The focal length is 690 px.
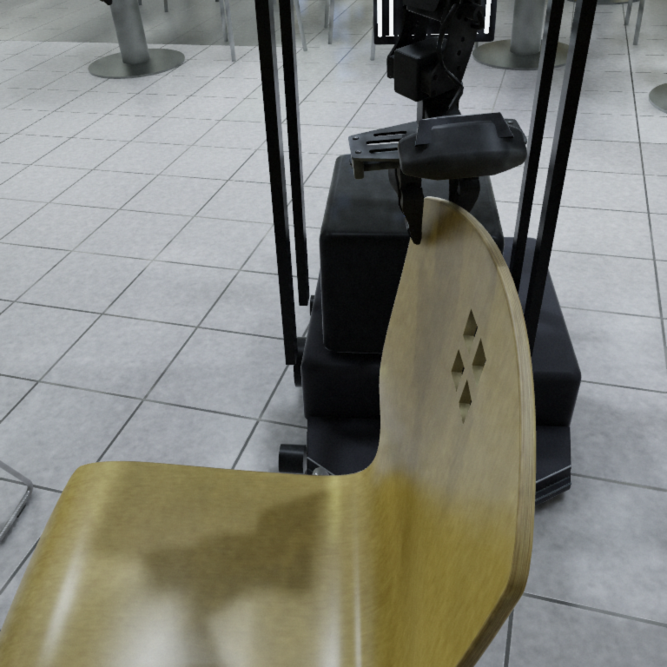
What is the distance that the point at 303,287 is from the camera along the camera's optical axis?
1547 mm

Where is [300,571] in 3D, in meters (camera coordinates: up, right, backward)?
(-0.266, -0.037, -0.776)

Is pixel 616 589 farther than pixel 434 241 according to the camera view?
Yes

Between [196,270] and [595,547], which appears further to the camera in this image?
[196,270]

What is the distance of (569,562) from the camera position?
1256 millimetres

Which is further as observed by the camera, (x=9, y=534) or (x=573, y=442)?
(x=573, y=442)

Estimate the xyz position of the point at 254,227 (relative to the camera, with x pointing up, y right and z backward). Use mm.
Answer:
(356, -265, -2339)

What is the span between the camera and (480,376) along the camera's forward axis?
49.9 centimetres

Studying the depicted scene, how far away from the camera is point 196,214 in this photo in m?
2.447

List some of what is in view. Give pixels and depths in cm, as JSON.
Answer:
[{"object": "wooden chair", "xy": [16, 474], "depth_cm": 139.6}]

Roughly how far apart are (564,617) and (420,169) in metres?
0.967

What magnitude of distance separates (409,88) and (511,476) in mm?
309

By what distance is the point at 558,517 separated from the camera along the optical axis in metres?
1.336

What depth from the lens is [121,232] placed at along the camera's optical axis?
7.771 ft

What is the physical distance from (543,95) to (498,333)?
93.7cm

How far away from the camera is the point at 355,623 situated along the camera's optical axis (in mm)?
723

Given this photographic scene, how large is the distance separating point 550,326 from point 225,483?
88.8 centimetres

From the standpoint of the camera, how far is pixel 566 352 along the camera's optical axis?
1.416 meters
